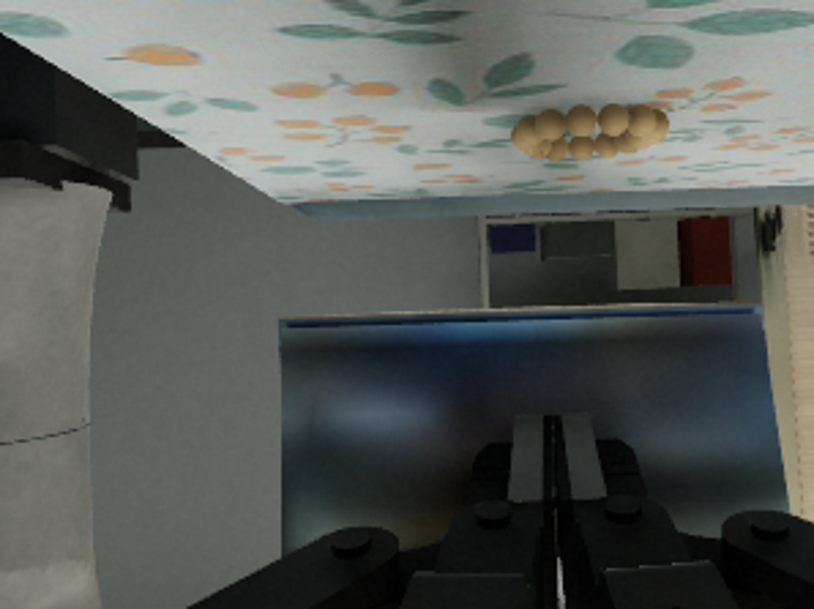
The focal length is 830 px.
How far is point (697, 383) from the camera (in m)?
0.155
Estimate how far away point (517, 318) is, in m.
0.159
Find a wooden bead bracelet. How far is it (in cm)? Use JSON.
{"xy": [553, 126], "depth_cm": 37.7}
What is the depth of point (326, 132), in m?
0.414
